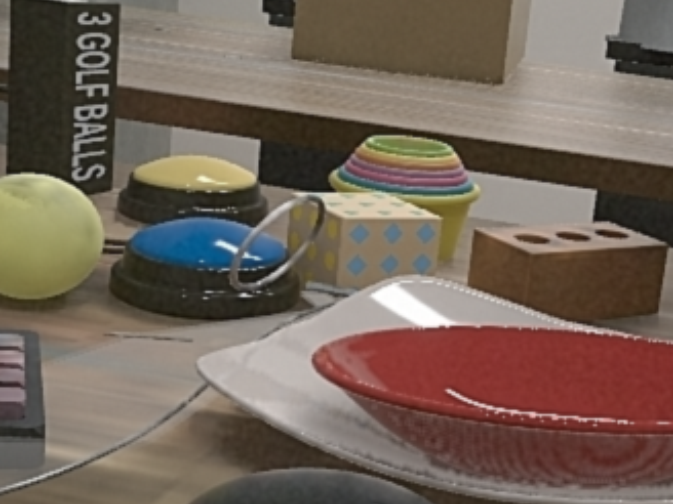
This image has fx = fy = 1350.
**Question:** Work out whether the red bowl at (522, 384) or the brown cardboard box at (429, 1) is the more distant one.
**Answer:** The brown cardboard box.

**Question:** Of the point at (91, 17) and the point at (195, 445), which is a longer way from the camera?
**Answer:** The point at (91, 17).

**Question:** Please compare the point at (382, 357) and the point at (513, 314) and say which is nearer to the camera.
**Answer:** The point at (382, 357).

**Question:** What's the depth to the point at (544, 345)?
**Answer:** About 536 mm.

**Question:** Depth reading at the point at (343, 414)?
**Answer:** About 495 mm.

**Question:** 700 mm — is the point at (364, 46) closer than that to the camera? Answer yes or no.
**Answer:** No.

**Question:** Now find how far the red bowl at (522, 384) is from the point at (544, 345).
**Answer:** About 23 mm.

